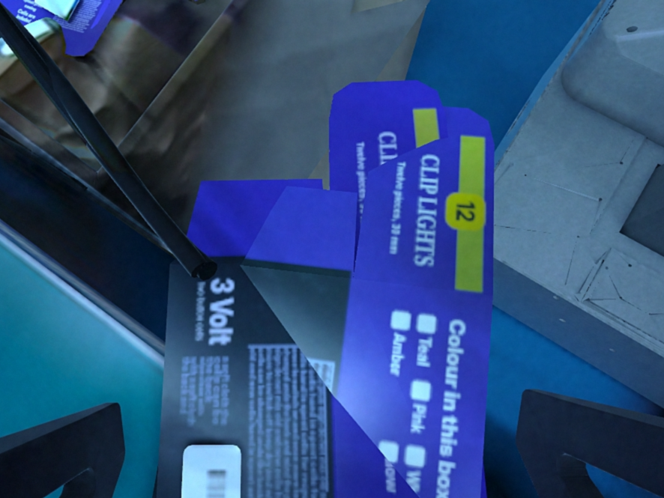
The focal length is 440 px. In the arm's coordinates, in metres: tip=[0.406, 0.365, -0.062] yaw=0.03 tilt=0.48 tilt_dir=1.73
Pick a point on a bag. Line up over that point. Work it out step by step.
Bag: at (84, 112)
Where the gripper would land: (320, 417)
Gap right in the image ~ -0.045 m
Gap up in the image ~ 0.060 m
Image right, in the arm's axes = (cos(yaw), sin(yaw)) = (cos(0.03), sin(0.03)) = (1.000, 0.030)
Image up, in the arm's axes = (-sin(yaw), cos(yaw)) = (-0.030, 1.000)
Move = gap right * image right + gap up * image up = -0.045 * (1.000, 0.030) + 0.060 * (-0.030, 1.000) = (-0.047, 0.059) m
New position = tip + move = (0.406, 0.365) + (-0.047, 0.059) = (0.359, 0.424) m
Length of the move = sqrt((-0.047)**2 + 0.059**2) = 0.075 m
Lined up already (within 0.02 m)? 0.075 >= 0.02, so no
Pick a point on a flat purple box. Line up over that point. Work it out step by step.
Flat purple box: at (422, 319)
Where the gripper would land: (320, 417)
Gap right in the image ~ 0.026 m
Gap up in the image ~ 0.023 m
Image right, in the arm's axes = (cos(yaw), sin(yaw)) = (cos(0.03), sin(0.03)) = (1.000, 0.030)
Image up, in the arm's axes = (-sin(yaw), cos(yaw)) = (-0.030, 1.000)
Move = gap right * image right + gap up * image up = 0.026 * (1.000, 0.030) + 0.023 * (-0.030, 1.000) = (0.025, 0.024) m
New position = tip + move = (0.406, 0.365) + (0.025, 0.024) = (0.431, 0.389) m
Length of the move = sqrt(0.025**2 + 0.024**2) = 0.035 m
Lined up already (within 0.02 m)? 0.035 >= 0.02, so no
